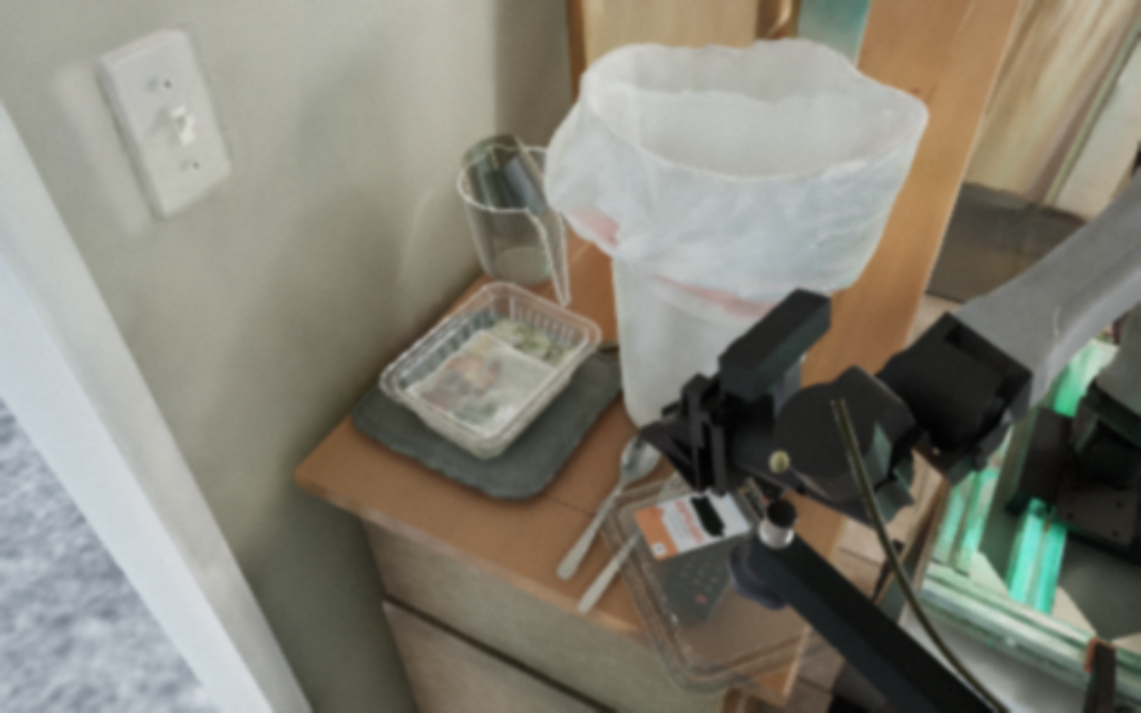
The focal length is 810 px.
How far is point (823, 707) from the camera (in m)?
1.465
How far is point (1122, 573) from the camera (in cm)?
82.5
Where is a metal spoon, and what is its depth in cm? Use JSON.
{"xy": [634, 462], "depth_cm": 76.1}
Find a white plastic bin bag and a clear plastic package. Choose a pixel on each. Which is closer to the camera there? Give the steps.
White plastic bin bag: at (796, 145), depth ≈ 68.7 cm
Clear plastic package: at (584, 339), depth ≈ 78.1 cm
Comparison: 68.7 < 78.1
Closer to the camera: white plastic bin bag
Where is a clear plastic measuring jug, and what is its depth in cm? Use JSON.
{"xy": [522, 259], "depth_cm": 91.0}
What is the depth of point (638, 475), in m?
0.750
